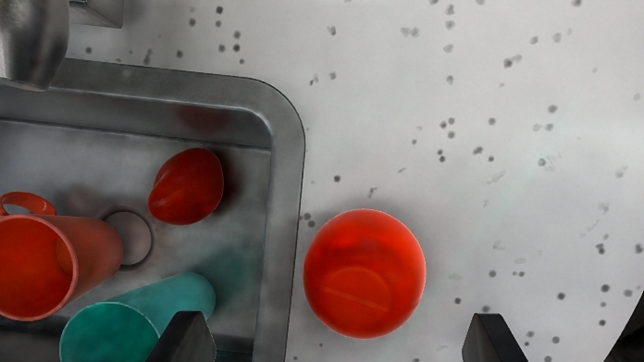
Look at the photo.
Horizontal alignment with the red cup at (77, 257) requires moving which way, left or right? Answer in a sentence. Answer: The red cup at (77, 257) is positioned to the gripper's left.
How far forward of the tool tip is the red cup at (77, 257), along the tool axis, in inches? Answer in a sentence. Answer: The axial distance from the jaws to the red cup at (77, 257) is 2.0 inches.
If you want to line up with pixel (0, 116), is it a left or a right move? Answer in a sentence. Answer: From the hand's current position, pixel (0, 116) is to the left.
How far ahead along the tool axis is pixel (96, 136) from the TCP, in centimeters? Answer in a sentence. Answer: The gripper's remaining advance to be level with pixel (96, 136) is 12.0 centimeters.
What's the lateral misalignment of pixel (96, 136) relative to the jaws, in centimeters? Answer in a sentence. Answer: The left/right gap between the gripper fingers and pixel (96, 136) measures 16.3 centimeters to the left.
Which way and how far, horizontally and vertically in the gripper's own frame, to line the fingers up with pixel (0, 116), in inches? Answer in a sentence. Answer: The sideways and vertical offset from the gripper's axis to pixel (0, 116) is 8.7 inches to the left and 1.3 inches up.
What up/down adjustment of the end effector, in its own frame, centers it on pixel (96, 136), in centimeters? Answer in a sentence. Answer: For the arm to point straight at pixel (96, 136), its up/down shift in the end effector's frame is 2.0 centimeters up.
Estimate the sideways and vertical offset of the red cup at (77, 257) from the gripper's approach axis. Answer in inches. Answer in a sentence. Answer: In the gripper frame, pointing the fingers straight at the red cup at (77, 257) calls for a shift of 5.6 inches to the left and 0.9 inches down.
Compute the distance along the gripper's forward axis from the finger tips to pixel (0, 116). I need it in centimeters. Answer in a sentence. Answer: Pixel (0, 116) lies ahead of the gripper tips, along the gripper axis, by 12.2 centimeters.
